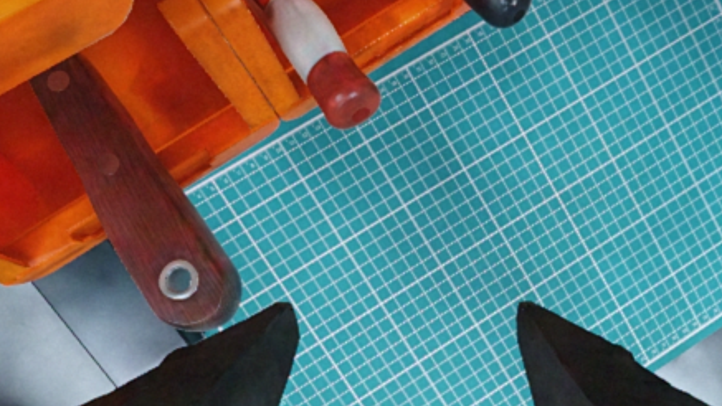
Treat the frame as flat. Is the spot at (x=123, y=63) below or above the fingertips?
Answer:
In the frame, the spot at (x=123, y=63) is above the fingertips.
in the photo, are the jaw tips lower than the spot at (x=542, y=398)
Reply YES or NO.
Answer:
NO.
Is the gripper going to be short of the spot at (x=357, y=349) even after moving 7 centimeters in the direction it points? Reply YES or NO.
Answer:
YES
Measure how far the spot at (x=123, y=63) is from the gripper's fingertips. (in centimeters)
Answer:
The fingertips are 16.8 centimeters from the spot at (x=123, y=63).
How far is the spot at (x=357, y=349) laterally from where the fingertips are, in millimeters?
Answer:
Roughly 46 millimeters to the left for the spot at (x=357, y=349).
